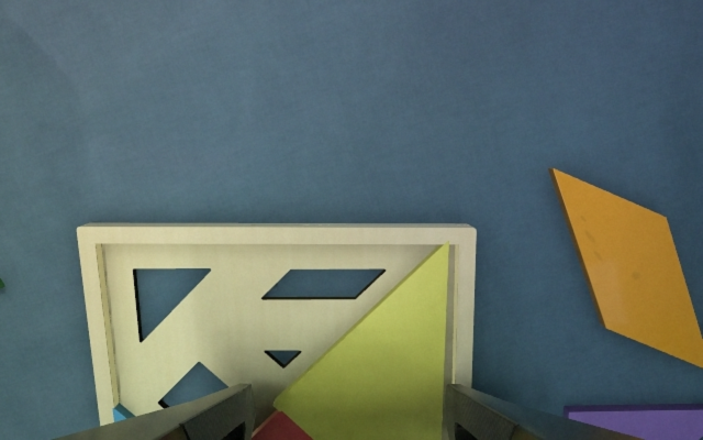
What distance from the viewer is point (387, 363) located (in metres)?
0.152

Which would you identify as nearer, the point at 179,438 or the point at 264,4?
the point at 179,438

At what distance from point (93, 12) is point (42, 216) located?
7.1 centimetres

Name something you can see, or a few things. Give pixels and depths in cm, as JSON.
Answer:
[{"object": "tangram board", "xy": [240, 345], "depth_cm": 15.6}]

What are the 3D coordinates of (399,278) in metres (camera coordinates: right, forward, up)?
(0.017, 0.152, -0.020)

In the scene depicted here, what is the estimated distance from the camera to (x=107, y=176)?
149mm

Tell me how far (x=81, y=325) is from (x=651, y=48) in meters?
0.217

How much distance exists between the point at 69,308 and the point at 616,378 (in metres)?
0.201

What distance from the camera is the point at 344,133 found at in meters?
0.147

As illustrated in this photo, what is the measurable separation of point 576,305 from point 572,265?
0.049 ft

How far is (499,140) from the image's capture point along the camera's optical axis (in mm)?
147

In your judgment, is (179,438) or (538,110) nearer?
(179,438)

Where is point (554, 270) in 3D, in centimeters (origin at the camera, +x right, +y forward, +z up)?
(7.2, 15.4, -1.8)

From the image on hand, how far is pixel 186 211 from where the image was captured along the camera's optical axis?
5.96 inches

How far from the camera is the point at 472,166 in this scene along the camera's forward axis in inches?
5.84

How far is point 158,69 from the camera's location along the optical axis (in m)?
0.144

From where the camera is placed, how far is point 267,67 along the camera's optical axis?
143 millimetres
